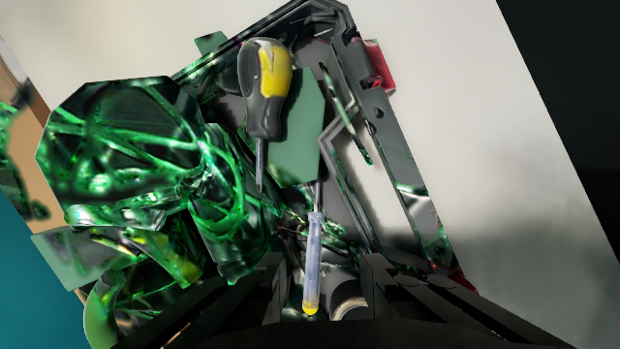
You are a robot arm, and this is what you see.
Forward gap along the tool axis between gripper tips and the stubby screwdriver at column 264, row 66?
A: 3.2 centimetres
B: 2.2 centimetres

B

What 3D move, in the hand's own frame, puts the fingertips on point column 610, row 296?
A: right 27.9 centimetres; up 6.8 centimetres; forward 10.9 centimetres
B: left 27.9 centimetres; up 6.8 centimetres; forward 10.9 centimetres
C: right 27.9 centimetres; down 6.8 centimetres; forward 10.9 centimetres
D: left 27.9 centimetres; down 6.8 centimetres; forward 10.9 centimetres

C

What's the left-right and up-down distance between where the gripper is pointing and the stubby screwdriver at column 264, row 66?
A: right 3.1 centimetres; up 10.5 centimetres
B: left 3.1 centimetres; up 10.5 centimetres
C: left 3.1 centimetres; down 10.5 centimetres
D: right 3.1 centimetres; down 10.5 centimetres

B

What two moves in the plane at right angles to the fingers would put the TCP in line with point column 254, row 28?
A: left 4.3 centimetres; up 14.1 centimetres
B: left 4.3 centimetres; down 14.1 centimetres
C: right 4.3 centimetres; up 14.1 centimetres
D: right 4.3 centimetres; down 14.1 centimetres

A

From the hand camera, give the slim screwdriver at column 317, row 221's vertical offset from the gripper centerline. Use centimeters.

Up 0.8 centimetres

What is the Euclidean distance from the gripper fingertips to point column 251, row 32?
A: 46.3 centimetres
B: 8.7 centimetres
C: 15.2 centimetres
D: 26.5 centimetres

C

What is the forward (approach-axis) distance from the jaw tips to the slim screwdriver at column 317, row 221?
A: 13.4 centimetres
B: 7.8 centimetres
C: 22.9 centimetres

B

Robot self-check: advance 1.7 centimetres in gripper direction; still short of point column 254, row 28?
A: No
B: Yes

B

